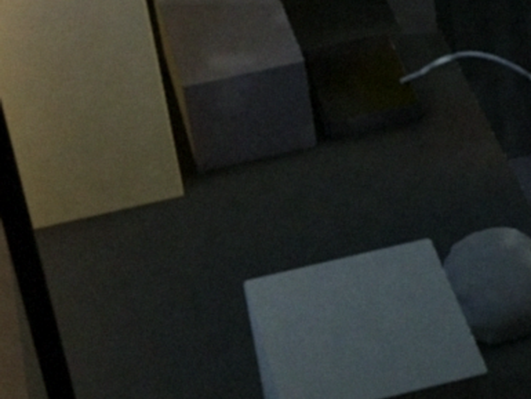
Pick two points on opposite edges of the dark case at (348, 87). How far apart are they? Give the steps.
Real size ≈ 15.3 cm
Edge pixels: (313, 96), (406, 75)
Apparent size = √((406 − 313)² + (96 − 75)²) = 95 px
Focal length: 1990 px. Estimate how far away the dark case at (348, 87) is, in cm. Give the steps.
Depth = focal length × real size / apparent size = 1990 × 15.3 / 95 = 320.5 cm
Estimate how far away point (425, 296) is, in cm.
240.2
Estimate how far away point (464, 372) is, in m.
2.282
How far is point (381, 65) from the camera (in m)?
3.201
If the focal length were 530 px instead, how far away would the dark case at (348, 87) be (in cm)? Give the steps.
Depth = focal length × real size / apparent size = 530 × 15.3 / 95 = 85.4 cm
